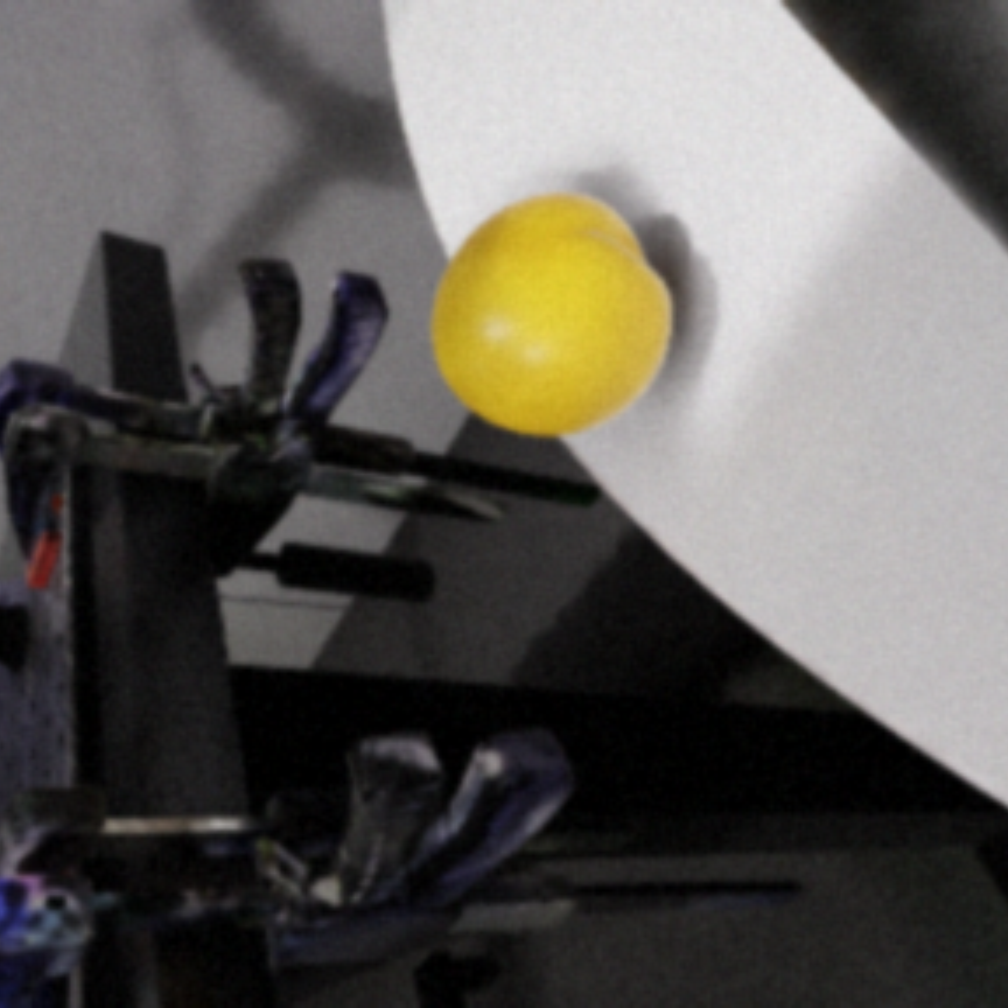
**Width across the orange yellow fruit, please. In m, please. Roughly is fine.**
The orange yellow fruit is approximately 0.05 m in width.

**Quick one: depth of the orange yellow fruit? In m, please. Roughly is fine.**
The distance between the camera and the orange yellow fruit comes out to 0.22 m.

